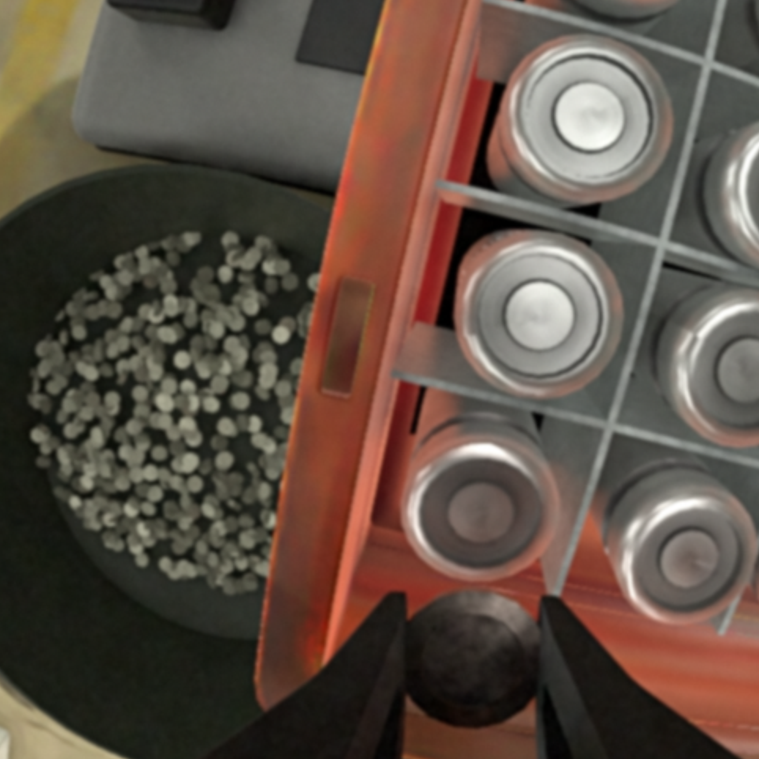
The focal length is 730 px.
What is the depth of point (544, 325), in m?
0.137
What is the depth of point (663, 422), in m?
0.167
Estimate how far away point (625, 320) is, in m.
0.155
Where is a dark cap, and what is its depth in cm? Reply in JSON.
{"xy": [454, 644], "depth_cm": 11.2}
